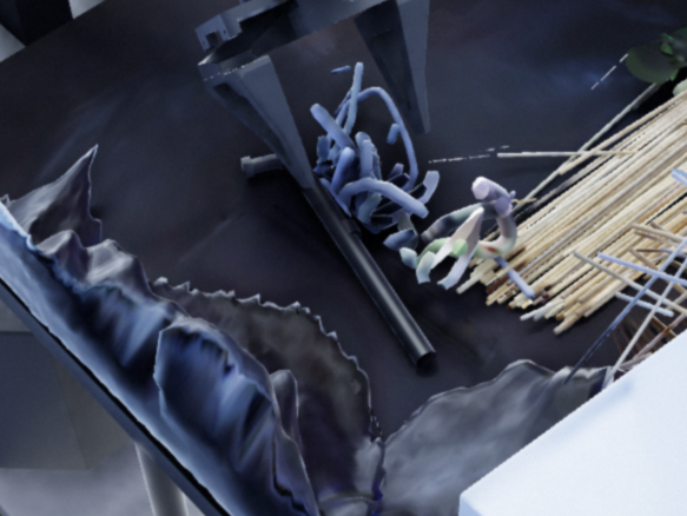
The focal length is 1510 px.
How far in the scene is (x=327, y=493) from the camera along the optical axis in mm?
726

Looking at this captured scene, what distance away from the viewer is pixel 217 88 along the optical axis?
2.657ft

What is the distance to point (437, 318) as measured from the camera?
2.686 feet

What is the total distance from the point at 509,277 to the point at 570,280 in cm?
3.3

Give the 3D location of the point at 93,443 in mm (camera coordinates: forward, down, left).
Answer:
(1295, 159, 214)

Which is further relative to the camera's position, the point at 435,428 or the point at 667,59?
the point at 667,59

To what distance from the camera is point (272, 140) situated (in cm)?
81.1

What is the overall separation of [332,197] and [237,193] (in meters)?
0.056

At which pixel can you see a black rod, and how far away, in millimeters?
[409, 339], 797 millimeters

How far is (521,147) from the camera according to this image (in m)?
0.893

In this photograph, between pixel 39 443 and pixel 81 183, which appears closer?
pixel 81 183

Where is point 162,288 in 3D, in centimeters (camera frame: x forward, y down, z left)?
(82.9, 1.7, 10.0)

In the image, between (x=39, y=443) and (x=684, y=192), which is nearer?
(x=684, y=192)

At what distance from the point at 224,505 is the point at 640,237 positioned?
0.279 metres

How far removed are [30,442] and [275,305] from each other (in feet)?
1.735

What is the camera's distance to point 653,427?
534mm

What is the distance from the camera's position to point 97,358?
75.9 centimetres

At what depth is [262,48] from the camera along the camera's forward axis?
815 mm
